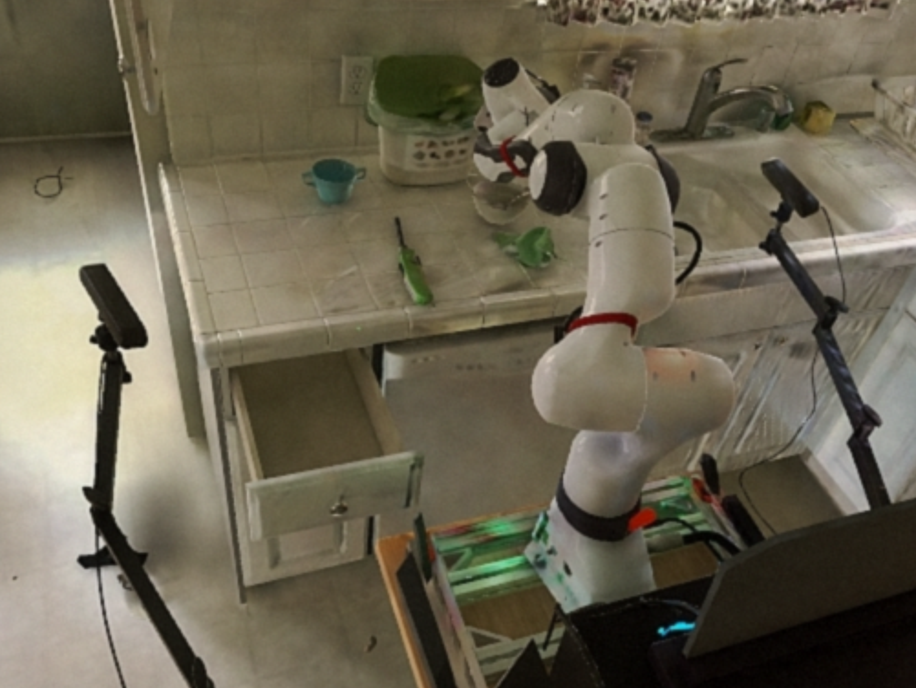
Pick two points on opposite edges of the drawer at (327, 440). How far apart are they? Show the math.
Real size ≈ 26.7 cm
Edges: (245, 453), (396, 431)
Apparent size = √((396 - 245)² + (453 - 431)²) = 153 px
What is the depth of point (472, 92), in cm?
187.4
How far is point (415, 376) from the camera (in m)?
1.74
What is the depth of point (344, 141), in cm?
201.9
